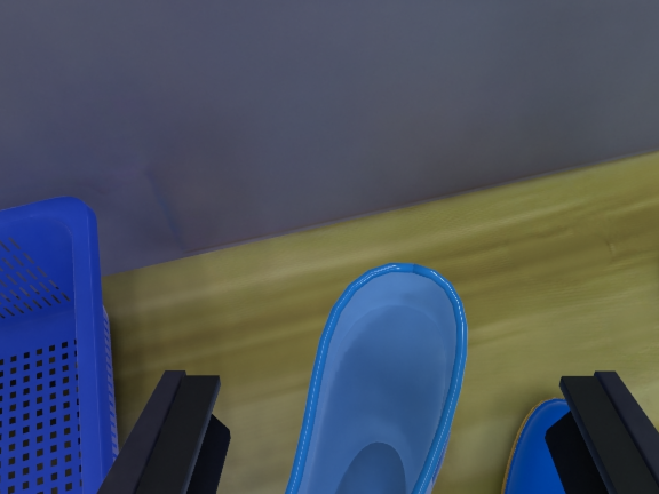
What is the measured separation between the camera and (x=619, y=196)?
429 millimetres

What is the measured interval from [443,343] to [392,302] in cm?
1.6

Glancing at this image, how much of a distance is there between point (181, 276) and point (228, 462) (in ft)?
0.494

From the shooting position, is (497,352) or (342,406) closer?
(342,406)

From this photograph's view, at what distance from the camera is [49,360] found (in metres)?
0.392

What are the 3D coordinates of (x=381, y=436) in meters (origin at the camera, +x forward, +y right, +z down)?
(0.229, 0.024, 0.086)

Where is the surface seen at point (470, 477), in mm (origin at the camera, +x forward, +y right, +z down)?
(335, 96, 156)

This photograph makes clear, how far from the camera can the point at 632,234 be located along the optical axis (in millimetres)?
411

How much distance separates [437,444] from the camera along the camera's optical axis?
9.6cm

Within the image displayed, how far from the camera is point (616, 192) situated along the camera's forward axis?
0.431 m

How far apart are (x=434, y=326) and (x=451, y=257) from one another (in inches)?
11.62

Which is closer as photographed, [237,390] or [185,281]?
[237,390]

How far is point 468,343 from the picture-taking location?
37.7 centimetres

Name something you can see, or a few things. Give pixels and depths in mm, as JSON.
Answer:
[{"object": "blue rubber boot", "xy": [413, 344], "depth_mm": 144}, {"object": "blue plastic mesh basket", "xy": [79, 265], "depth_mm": 312}]

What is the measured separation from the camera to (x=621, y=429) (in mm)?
94

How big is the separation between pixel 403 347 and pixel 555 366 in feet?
0.878

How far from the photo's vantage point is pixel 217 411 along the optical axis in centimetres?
36.7

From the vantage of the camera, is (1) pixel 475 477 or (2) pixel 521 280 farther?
(2) pixel 521 280
